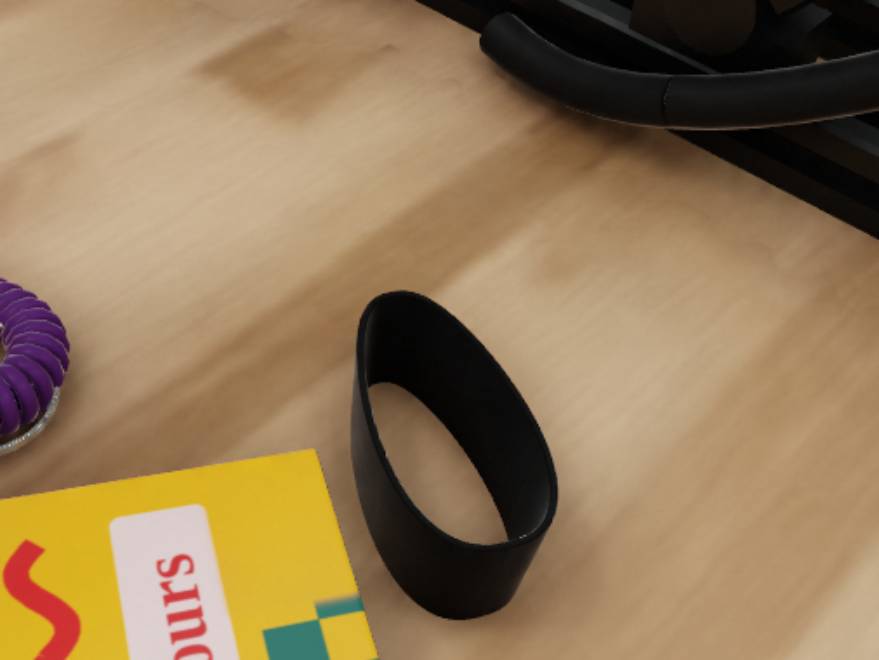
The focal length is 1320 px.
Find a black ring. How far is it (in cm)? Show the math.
Pixel: (502, 454)
Opposite edges: (354, 481), (536, 420)
Size in the image = √((536 - 354)² + (481 - 420)²) = 192 px
Physical size ≈ 3.1 cm
Distance from the camera = focal length × physical size / size in the image = 1320 × 3.1 / 192 = 21.3 cm
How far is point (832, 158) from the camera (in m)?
0.27
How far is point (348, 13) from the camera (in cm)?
32.0
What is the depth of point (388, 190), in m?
0.27
